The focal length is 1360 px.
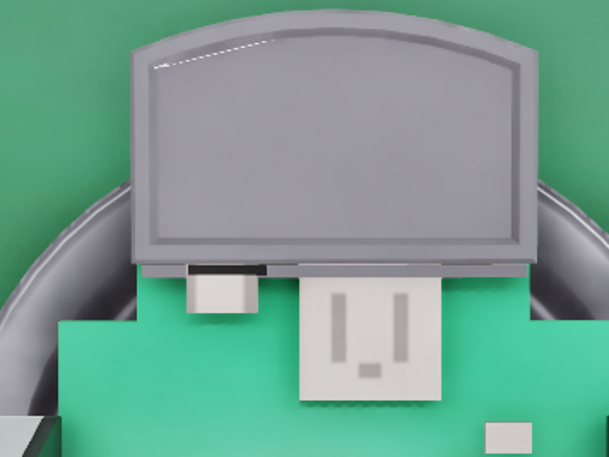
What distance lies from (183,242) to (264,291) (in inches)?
0.42

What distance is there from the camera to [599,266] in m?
0.16

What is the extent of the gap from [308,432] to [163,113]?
0.04m

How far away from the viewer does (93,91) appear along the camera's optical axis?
182 millimetres

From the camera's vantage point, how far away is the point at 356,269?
5.76 inches

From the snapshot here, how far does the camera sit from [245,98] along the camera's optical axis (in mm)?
145

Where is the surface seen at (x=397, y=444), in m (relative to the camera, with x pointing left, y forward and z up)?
(-0.010, 0.149, -0.024)

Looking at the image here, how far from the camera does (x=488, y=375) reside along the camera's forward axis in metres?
0.15

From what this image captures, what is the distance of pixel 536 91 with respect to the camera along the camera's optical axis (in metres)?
0.14

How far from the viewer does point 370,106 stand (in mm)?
145

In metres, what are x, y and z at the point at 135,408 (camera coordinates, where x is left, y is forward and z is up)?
(0.018, 0.150, -0.020)

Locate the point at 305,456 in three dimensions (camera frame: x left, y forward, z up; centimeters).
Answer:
(0.0, 15.0, -2.5)

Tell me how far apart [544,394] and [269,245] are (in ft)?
0.11

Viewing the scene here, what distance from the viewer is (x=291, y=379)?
0.490ft

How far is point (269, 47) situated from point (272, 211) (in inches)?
0.69

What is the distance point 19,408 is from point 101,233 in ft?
0.07

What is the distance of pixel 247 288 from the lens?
0.15 meters
